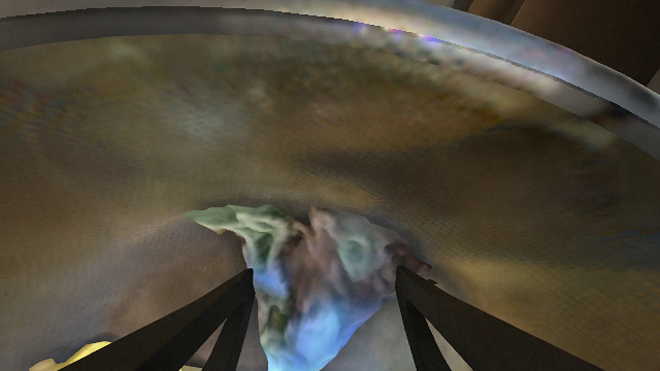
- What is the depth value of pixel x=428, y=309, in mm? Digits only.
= 77
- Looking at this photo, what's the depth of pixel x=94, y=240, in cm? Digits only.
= 9.0
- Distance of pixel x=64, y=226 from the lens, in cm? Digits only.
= 7.9
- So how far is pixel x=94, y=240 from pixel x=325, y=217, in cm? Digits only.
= 9.2
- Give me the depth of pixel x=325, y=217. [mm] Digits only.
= 91
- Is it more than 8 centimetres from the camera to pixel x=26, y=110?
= No
